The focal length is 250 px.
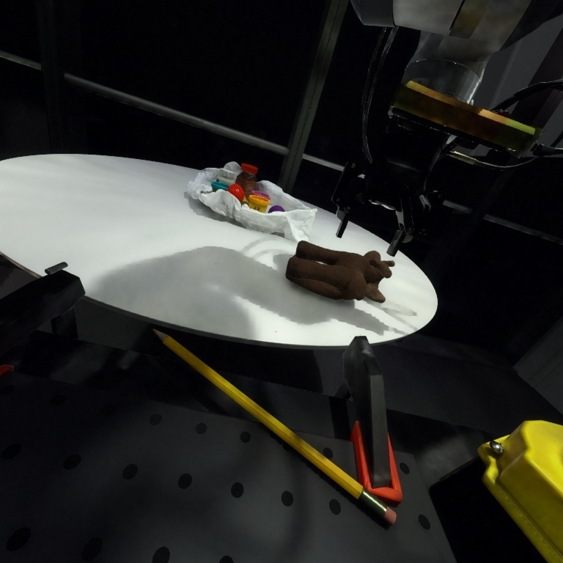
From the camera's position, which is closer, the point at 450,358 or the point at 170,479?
the point at 170,479

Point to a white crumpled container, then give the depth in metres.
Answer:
(297, 225), 0.590 metres

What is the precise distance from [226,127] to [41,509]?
1314mm

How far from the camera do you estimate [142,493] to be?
0.366 ft

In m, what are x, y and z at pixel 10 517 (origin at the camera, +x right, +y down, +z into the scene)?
(-0.102, 0.088, 0.095)

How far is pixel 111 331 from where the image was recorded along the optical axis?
3.694 ft

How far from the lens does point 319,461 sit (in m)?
0.138

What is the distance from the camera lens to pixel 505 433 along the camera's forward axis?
1279 millimetres

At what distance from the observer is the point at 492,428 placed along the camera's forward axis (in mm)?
1284

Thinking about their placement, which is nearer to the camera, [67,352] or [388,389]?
[67,352]

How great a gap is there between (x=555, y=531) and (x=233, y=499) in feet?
0.459

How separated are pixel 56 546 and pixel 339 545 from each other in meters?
0.114

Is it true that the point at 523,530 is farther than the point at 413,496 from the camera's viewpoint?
No

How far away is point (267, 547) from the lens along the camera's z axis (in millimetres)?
108

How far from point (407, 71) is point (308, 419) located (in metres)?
0.393

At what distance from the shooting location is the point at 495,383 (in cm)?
165.2

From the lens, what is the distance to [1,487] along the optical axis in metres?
0.101

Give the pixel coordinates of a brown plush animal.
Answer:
(333, 281)

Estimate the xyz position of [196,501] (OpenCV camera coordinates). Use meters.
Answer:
(-0.039, 0.100, 0.114)

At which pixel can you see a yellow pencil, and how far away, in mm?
(181, 350), 176 mm
